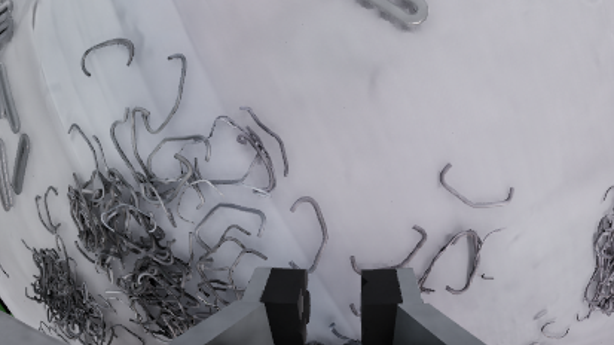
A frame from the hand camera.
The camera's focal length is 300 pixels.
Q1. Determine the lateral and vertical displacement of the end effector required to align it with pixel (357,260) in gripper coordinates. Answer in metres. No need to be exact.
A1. 0.01 metres to the right / 0.03 metres down

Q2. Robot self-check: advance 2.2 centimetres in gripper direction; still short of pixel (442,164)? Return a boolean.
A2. true

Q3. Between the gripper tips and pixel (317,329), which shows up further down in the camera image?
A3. pixel (317,329)

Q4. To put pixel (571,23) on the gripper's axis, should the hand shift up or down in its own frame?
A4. up

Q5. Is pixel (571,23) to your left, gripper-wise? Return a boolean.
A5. false

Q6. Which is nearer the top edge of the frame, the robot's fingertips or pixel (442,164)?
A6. pixel (442,164)

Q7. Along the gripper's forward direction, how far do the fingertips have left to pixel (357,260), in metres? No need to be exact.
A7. approximately 0.05 metres

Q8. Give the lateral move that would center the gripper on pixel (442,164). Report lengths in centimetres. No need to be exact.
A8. 4 centimetres to the right

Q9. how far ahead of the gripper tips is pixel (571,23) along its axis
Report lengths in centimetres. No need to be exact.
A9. approximately 5 centimetres

